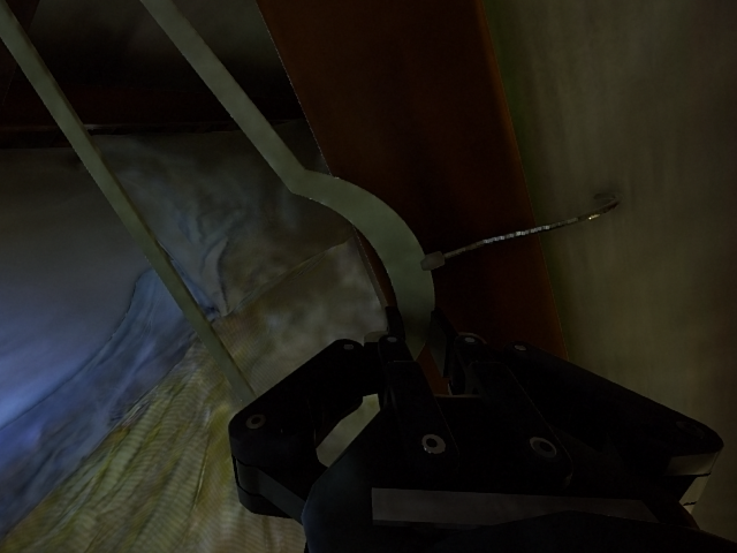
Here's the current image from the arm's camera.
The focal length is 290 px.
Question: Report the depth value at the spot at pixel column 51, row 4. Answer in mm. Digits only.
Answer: 399

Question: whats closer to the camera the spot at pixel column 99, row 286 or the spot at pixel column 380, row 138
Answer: spot at pixel column 380, row 138

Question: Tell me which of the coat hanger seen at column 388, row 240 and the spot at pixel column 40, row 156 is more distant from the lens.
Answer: spot at pixel column 40, row 156

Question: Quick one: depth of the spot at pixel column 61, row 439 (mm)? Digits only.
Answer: 421

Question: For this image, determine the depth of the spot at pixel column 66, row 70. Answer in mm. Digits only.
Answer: 523

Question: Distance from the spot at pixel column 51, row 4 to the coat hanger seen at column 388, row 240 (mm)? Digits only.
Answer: 646

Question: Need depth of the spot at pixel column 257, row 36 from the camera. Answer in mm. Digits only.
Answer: 699

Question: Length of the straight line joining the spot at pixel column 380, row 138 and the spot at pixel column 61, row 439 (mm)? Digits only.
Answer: 627

